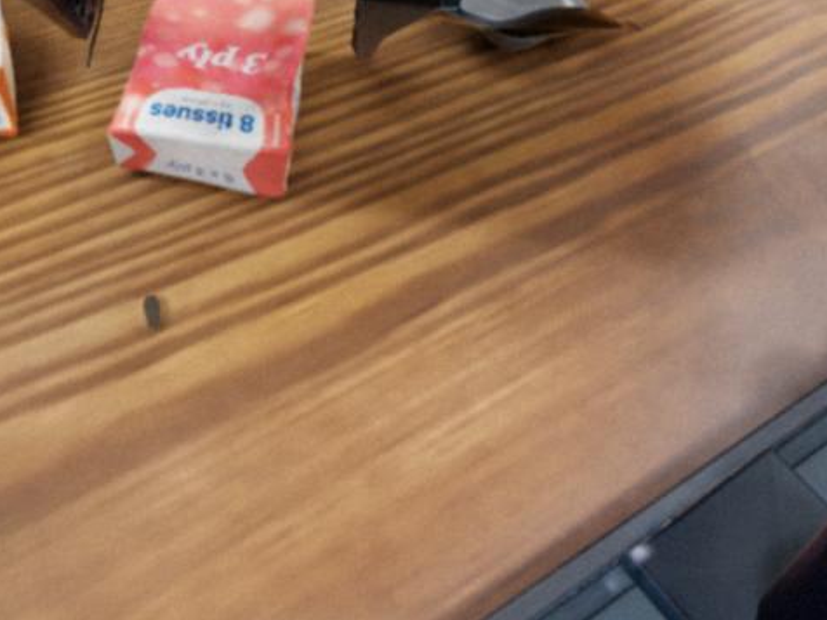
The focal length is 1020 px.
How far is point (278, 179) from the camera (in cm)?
32.4
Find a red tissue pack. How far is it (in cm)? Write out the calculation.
Pixel: (179, 105)
Edge pixels: (132, 72), (298, 98)
Apparent span = √((298 − 132)² + (98 − 72)²) = 168 px
True span ≈ 5.4 cm
Depth = focal length × true span / apparent span = 1020 × 5.4 / 168 = 32.8 cm
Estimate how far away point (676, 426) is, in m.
0.295
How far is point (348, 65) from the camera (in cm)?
38.1
